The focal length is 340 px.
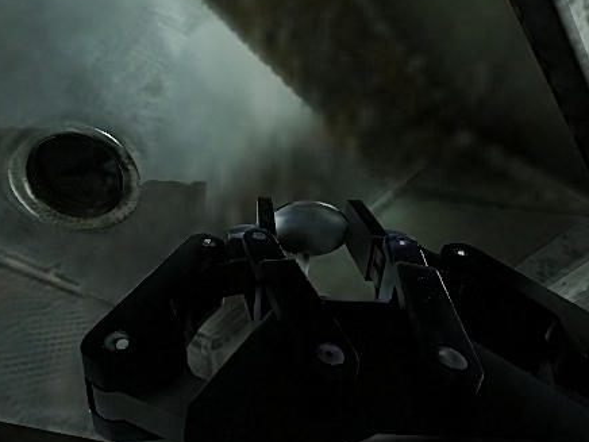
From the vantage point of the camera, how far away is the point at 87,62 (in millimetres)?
217

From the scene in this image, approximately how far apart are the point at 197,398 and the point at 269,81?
0.250 m

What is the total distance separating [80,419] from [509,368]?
314 millimetres

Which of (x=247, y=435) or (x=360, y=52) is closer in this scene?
(x=247, y=435)

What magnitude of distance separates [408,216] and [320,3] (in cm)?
21.6

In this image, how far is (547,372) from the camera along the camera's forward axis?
0.333ft

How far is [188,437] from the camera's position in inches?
2.67

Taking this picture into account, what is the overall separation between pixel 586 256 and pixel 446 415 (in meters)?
0.241

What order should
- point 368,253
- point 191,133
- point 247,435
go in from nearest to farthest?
point 247,435, point 368,253, point 191,133

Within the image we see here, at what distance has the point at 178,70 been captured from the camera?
24.1cm

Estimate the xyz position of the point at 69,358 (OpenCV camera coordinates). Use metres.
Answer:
(-0.202, 0.121, 0.290)

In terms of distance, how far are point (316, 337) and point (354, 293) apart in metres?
0.288

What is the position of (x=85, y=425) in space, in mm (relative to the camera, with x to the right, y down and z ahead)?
(-171, 163, 272)

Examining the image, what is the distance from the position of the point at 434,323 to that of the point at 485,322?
0.053 metres

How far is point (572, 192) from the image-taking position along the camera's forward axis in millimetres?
274

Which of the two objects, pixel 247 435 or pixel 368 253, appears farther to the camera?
pixel 368 253

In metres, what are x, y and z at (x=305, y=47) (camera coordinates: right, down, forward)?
(0.008, -0.141, 0.261)

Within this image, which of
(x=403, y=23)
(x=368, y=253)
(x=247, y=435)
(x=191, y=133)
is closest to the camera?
(x=247, y=435)

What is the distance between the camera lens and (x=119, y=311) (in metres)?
0.083

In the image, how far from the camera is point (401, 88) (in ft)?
1.017

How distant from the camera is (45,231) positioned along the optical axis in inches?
11.35

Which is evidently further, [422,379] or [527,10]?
[527,10]

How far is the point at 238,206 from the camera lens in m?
0.336
